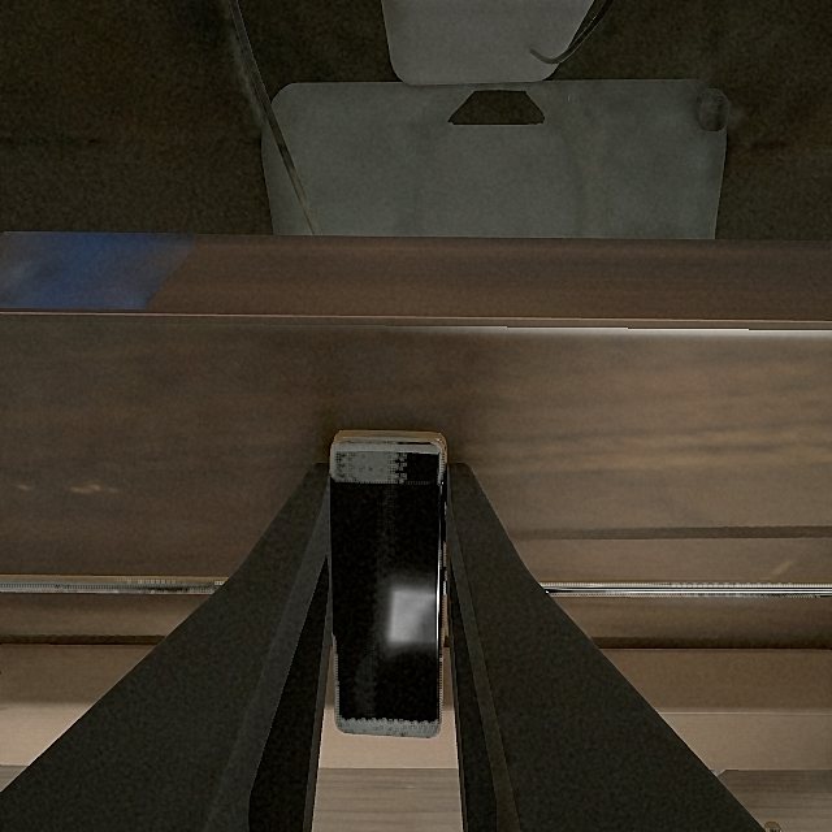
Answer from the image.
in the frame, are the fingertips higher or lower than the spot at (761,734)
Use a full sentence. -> In the frame, the fingertips appear higher than the spot at (761,734).
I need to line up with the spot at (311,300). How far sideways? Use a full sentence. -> Relative to the jaws, the side-to-side position of the spot at (311,300) is 1.1 centimeters to the left.
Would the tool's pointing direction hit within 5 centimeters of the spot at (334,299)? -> yes
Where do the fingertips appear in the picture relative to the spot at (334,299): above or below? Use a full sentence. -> The fingertips appear below the spot at (334,299) in the picture.
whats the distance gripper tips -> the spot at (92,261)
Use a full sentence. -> The distance separating the spot at (92,261) from the fingertips is 5.9 centimeters.
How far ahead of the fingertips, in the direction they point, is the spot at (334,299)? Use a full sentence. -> The fingertips would come level with the spot at (334,299) after a forward move of 0.8 centimeters.
